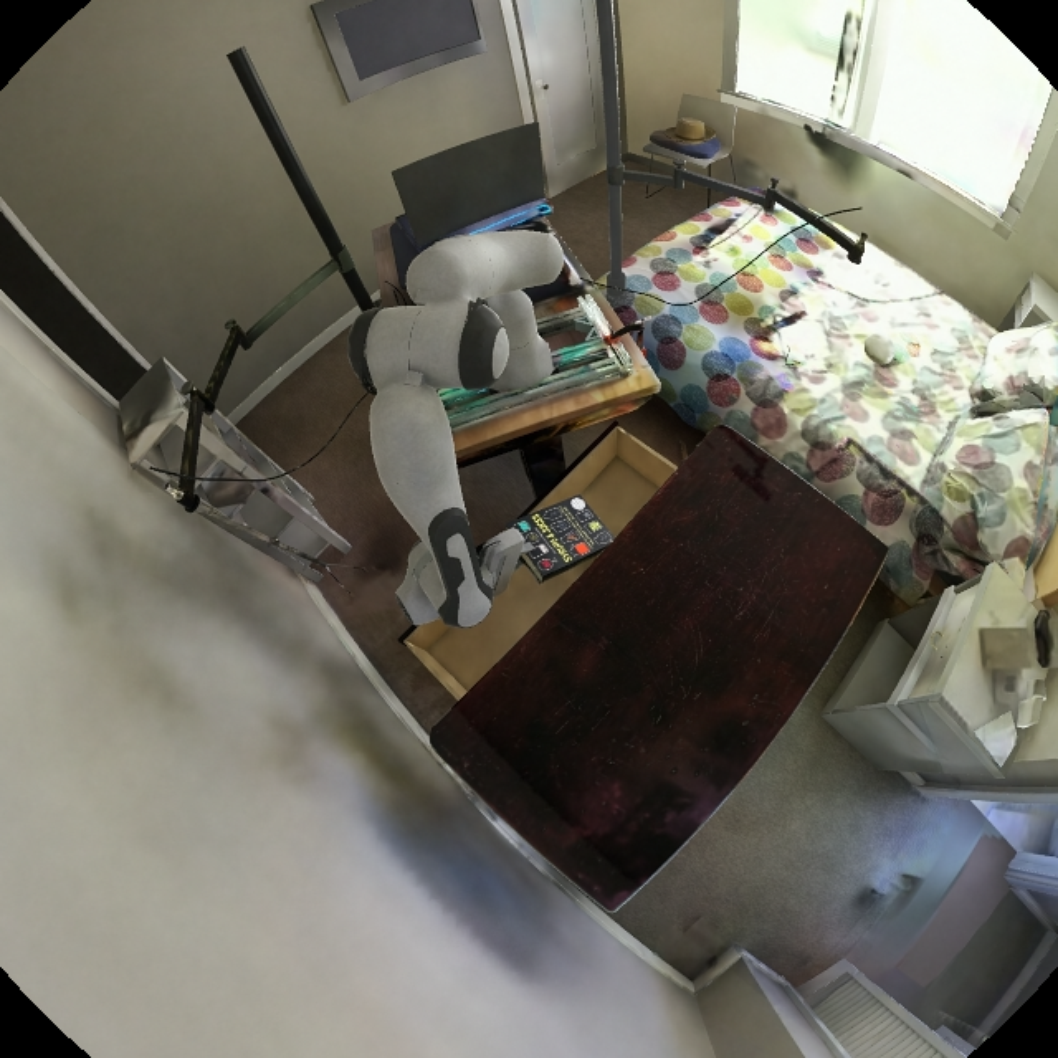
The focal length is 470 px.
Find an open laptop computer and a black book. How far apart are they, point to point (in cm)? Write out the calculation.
Open laptop computer: pixel (509, 192), depth ≈ 97.3 cm
Black book: pixel (564, 536), depth ≈ 103.0 cm
Offset across the image ≈ 86.4 cm
Depth offset = 103.0 − 97.3 = 5.7 cm
Total distance = √(offset across the image² + depth offset²) = √(86.4² + 5.7²) = 86.6 cm
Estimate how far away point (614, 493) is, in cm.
127.6
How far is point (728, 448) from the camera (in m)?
0.963
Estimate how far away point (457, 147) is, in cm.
79.4
